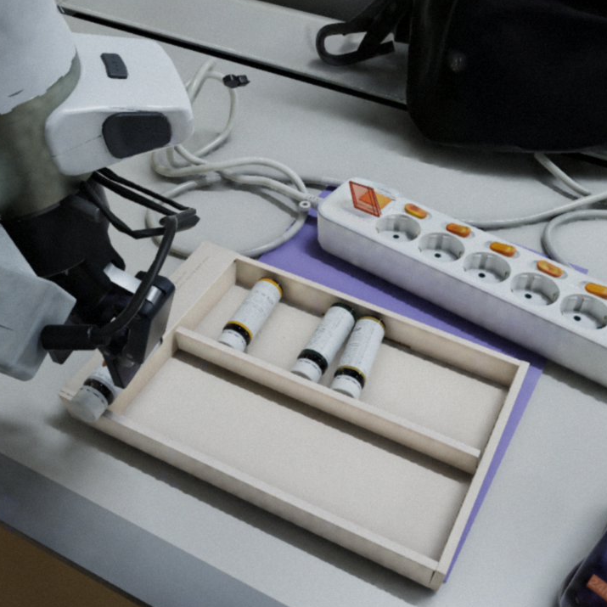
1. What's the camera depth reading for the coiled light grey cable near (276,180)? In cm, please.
75 cm.
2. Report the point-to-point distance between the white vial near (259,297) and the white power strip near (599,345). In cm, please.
26 cm.
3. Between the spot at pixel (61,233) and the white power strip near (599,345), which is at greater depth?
The white power strip near (599,345).
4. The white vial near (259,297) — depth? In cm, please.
60 cm.
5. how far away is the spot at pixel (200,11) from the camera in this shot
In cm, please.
103 cm.
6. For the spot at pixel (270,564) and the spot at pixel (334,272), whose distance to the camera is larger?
The spot at pixel (334,272).
